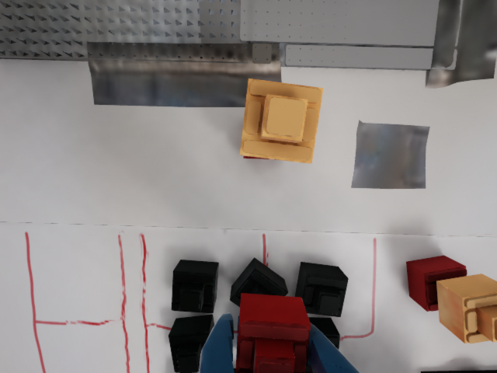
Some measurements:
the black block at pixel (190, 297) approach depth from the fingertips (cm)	4
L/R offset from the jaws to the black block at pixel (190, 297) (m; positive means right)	-0.05
